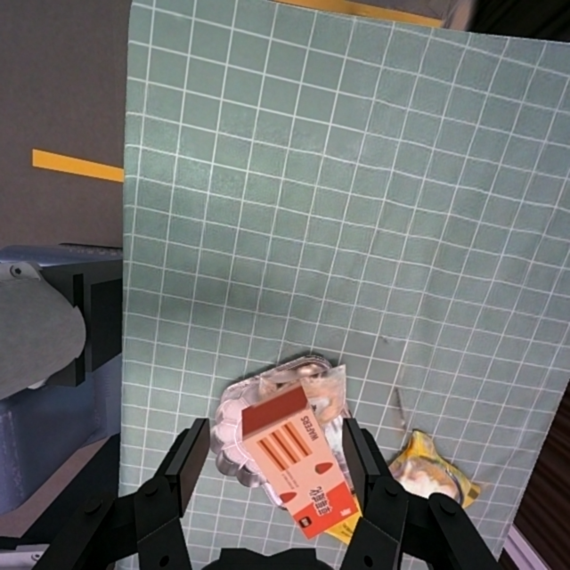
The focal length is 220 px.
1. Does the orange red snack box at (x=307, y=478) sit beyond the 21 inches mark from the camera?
nope
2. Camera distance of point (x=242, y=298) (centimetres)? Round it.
Roughly 32 centimetres.
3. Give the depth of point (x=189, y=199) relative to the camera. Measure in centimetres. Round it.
Its depth is about 30 centimetres.
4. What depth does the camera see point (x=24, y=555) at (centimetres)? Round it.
Its depth is about 38 centimetres.
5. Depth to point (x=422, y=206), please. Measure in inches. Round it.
Around 12 inches.
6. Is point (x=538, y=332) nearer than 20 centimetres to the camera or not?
nope
